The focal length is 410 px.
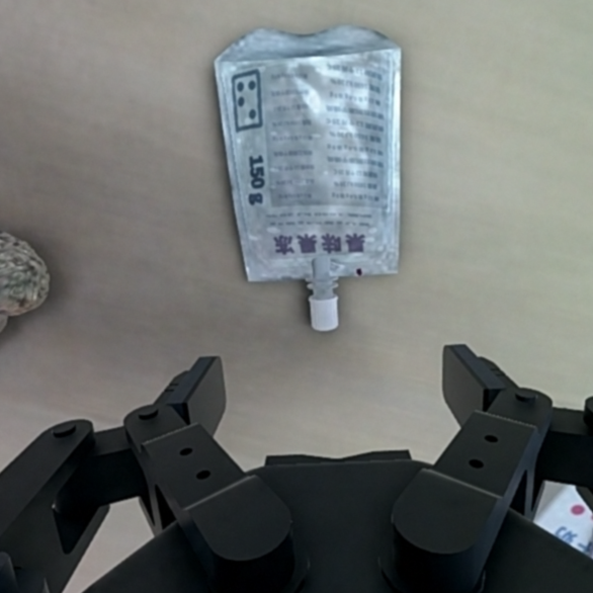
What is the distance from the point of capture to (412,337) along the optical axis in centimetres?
22.2

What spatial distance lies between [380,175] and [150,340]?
0.154m

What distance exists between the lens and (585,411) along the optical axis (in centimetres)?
9.4

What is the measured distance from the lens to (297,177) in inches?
7.21

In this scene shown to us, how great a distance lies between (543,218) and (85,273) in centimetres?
24.5

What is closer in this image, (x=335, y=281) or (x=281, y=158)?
(x=281, y=158)

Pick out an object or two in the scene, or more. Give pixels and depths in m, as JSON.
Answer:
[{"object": "silvery drink pouch", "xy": [319, 137], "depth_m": 0.177}]

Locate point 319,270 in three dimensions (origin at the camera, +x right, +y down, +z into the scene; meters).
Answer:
(0.012, -0.013, 0.204)

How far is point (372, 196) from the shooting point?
0.624ft

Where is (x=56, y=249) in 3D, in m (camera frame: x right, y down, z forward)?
(-0.128, -0.025, 0.225)

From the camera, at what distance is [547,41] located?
0.603ft

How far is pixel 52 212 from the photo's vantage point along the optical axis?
0.220 m

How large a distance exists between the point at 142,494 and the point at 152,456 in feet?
0.109

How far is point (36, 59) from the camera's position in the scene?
0.665 ft

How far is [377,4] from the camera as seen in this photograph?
0.609 ft

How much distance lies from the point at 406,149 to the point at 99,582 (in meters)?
0.199

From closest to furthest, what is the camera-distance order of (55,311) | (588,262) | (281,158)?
(281,158), (588,262), (55,311)

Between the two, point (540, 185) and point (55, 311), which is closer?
point (540, 185)
